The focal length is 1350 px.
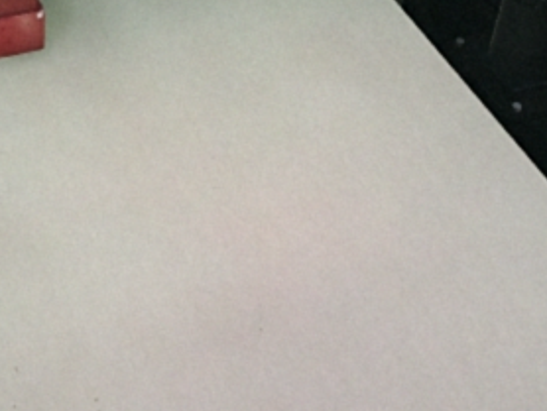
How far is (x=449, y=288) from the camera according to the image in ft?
3.809

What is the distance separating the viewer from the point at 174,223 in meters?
1.180

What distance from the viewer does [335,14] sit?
141.8 cm

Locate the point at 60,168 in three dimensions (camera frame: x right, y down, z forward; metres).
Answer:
(-0.193, -0.034, 1.213)

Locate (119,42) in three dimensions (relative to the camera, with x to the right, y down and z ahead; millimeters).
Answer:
(-155, -165, 1350)

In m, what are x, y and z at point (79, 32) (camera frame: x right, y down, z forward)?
(-0.196, -0.176, 1.355)

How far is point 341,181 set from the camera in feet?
4.066

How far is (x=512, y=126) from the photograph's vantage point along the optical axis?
133.3cm

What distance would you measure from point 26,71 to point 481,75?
1.456 ft

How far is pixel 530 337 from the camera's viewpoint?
1.132m

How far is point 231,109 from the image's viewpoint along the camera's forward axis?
1295 mm

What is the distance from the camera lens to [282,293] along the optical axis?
44.70 inches

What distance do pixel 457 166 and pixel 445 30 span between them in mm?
628

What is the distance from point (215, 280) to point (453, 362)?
0.672 ft

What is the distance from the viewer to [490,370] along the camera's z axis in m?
1.102
